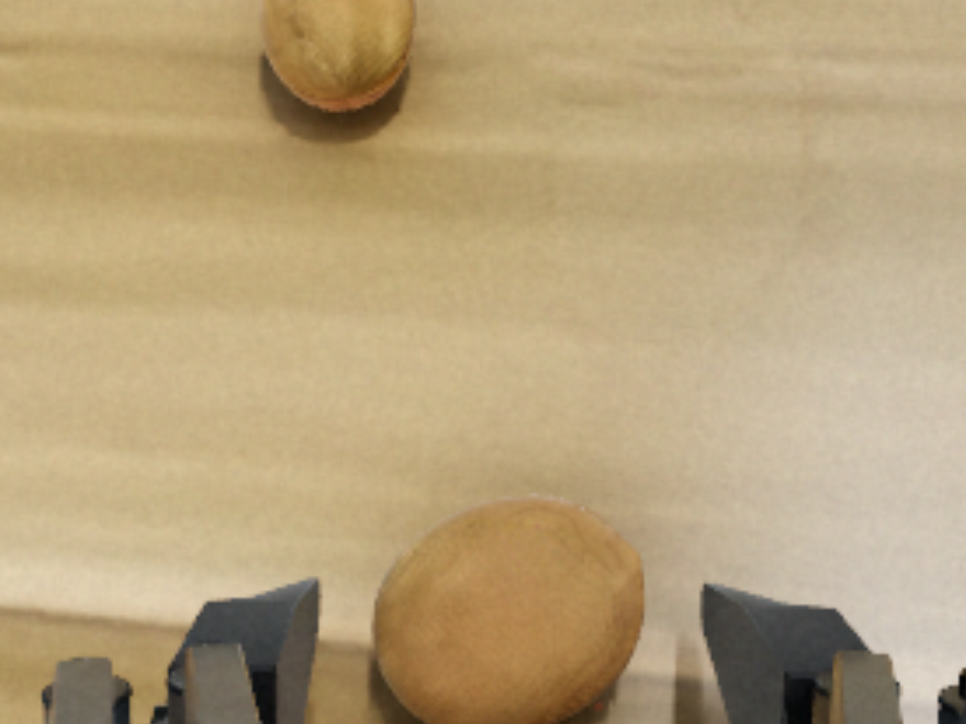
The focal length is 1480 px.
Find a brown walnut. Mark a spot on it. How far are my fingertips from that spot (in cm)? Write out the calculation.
Where the fingertips would meet: at (509, 587), depth ≈ 23.3 cm
Brown walnut: at (516, 568), depth ≈ 21.8 cm
Ahead = object depth - fingertip depth = 21.8 - 23.3 = -1.5 cm
Right of the fingertips ≈ 0.0 cm
Down from the fingertips ≈ -0.5 cm
Distance = sqrt(ahead^2 + right^2 + down^2) = sqrt((-1.5)^2 + 0.0^2 + (-0.5)^2) = 1.6 cm
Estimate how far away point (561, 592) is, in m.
0.22
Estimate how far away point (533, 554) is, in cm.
21.9
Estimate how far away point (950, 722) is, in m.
0.16
